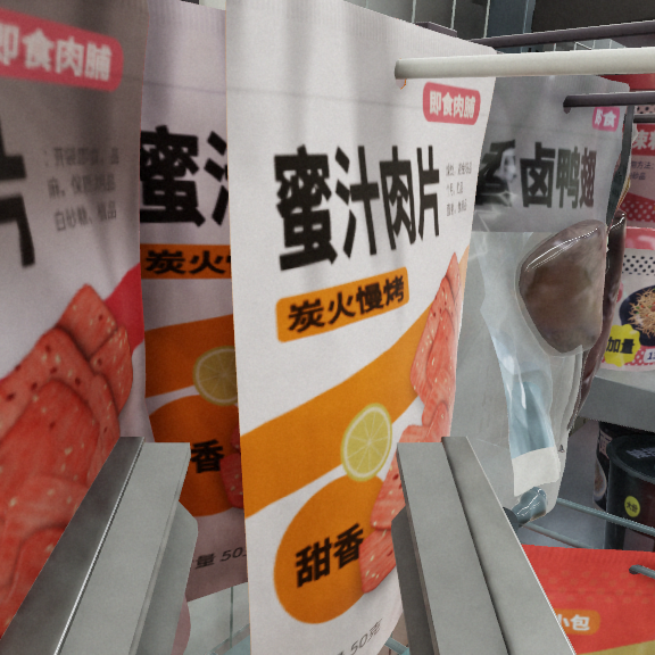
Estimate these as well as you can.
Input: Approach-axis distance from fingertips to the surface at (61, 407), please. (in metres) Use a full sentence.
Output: Along the tool axis, the surface at (61, 407) sits beyond the tool tip by 0.028 m.
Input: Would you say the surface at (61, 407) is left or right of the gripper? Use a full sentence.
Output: With the gripper as reference, the surface at (61, 407) sits to the left.
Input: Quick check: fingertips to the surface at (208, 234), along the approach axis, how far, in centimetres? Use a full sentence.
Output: The approach-axis offset between the TCP and the surface at (208, 234) is 10.5 cm.
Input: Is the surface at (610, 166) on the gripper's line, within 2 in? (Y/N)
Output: N
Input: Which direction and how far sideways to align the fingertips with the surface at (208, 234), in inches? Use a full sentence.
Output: Laterally, the surface at (208, 234) lies away from the gripper tips by 1.1 in left.
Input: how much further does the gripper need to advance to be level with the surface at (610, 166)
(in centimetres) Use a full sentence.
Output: The axial distance from the jaws to the surface at (610, 166) is 24.5 cm.
